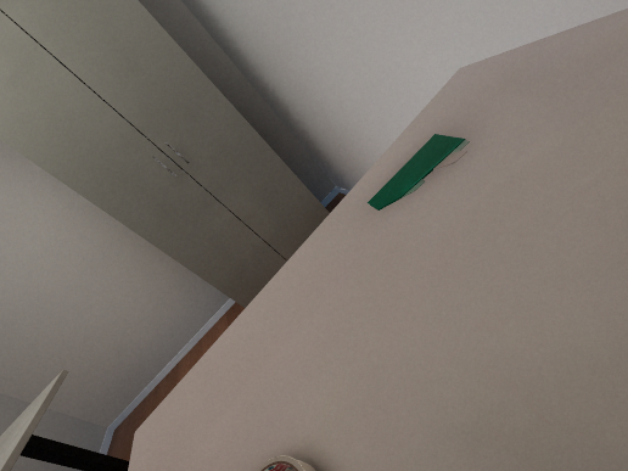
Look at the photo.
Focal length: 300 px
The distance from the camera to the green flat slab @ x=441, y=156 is 42.1cm.
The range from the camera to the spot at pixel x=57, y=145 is 156.5cm.
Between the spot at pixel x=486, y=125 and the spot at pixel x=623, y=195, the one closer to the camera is the spot at pixel x=623, y=195.
